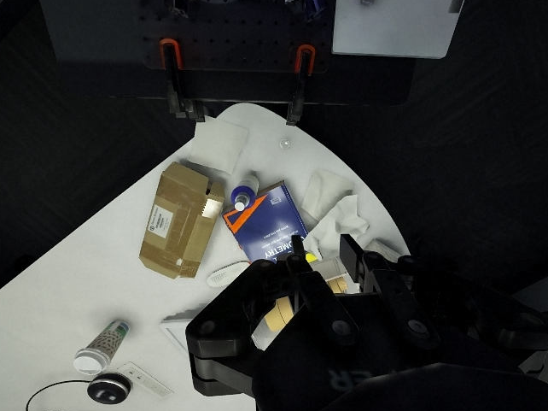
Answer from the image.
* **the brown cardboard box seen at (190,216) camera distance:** 20.4 inches
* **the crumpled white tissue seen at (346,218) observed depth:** 22.9 inches
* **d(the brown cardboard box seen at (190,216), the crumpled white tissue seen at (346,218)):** 16.4 inches
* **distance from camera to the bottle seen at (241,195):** 15.9 inches
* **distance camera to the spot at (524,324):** 2.7 inches
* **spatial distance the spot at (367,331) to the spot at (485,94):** 68.1 inches
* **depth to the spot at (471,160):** 49.7 inches
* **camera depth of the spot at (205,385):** 3.0 inches
